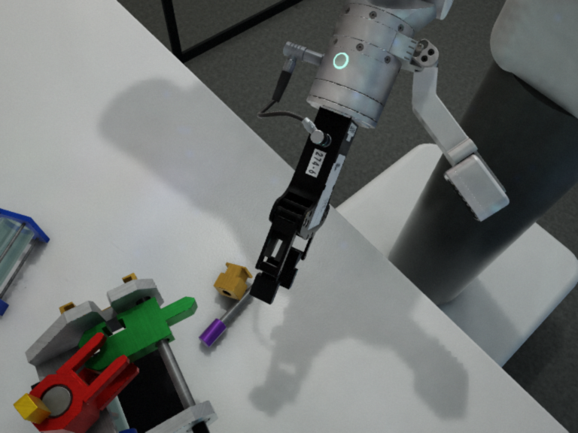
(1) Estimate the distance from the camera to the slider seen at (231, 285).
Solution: 443 millimetres
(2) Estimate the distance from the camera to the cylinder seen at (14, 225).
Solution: 448 millimetres
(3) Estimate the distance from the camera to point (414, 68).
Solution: 345 millimetres
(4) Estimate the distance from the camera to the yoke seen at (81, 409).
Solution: 296 millimetres
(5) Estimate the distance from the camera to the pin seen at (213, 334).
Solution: 430 millimetres
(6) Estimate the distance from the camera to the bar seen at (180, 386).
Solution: 320 millimetres
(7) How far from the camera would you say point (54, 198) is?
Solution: 509 millimetres
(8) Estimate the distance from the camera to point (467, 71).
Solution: 1699 millimetres
